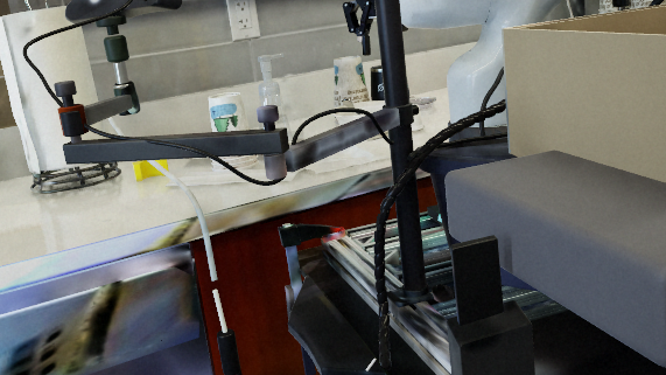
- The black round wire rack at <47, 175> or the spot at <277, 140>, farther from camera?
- The black round wire rack at <47, 175>
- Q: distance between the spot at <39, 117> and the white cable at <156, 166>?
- 0.29m
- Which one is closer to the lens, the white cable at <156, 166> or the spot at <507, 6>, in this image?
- The spot at <507, 6>
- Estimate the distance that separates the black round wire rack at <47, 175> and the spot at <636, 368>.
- 1.06m
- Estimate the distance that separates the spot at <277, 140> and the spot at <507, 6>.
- 0.51m
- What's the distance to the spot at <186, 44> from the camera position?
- 1.70m
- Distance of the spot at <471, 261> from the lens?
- 0.62m
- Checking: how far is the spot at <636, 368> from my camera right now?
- 0.75m
